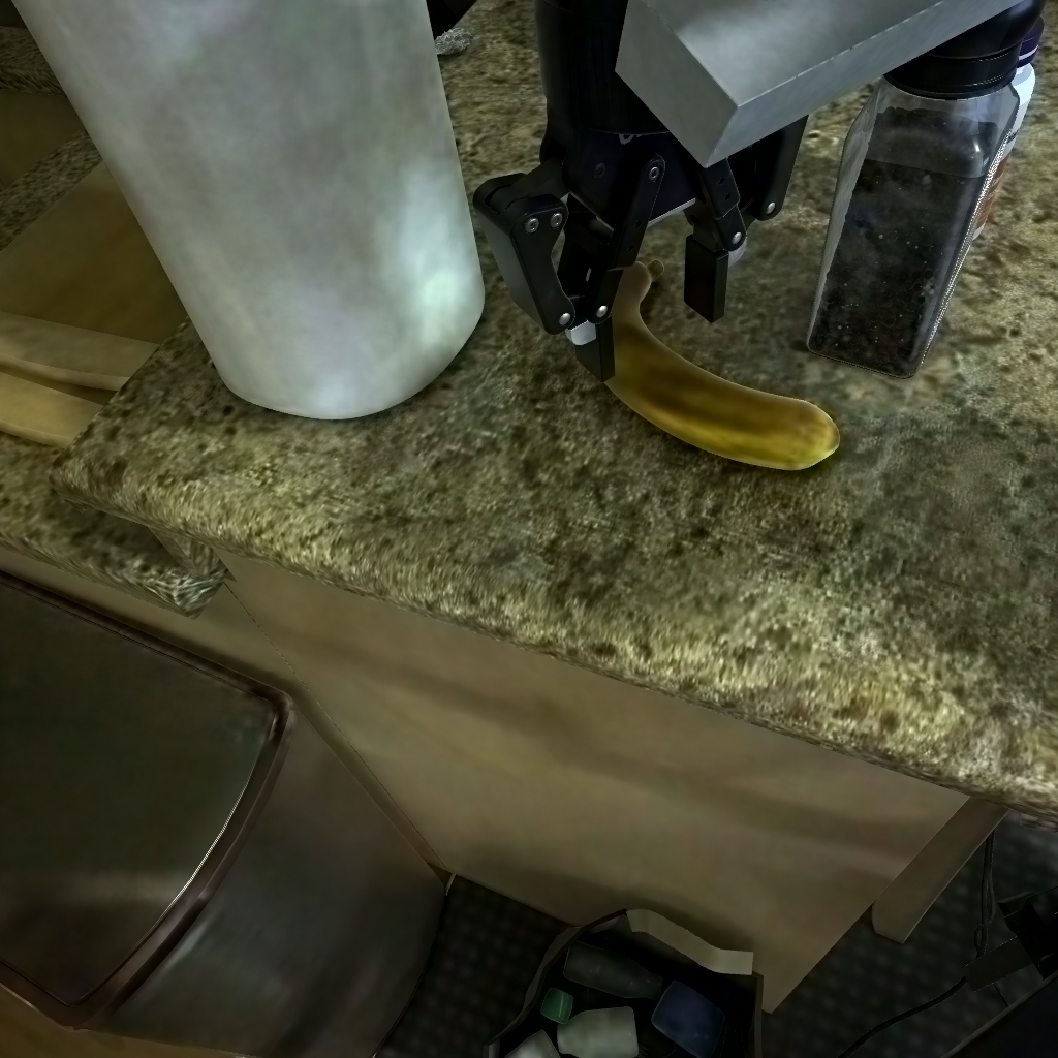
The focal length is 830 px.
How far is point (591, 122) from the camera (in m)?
0.27
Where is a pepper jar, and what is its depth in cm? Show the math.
Location: (905, 255)
Endpoints: (835, 182), (974, 232)
Apparent span = sqrt((974 - 835)**2 + (232 - 182)**2) = 148 px
Real span ~ 6.0 cm
Depth = focal length * real span / apparent span = 830 * 6.0 / 148 = 33.6 cm
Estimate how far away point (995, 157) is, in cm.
31.8
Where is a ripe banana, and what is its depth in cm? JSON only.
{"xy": [725, 410], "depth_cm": 36.5}
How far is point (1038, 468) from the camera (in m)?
0.36
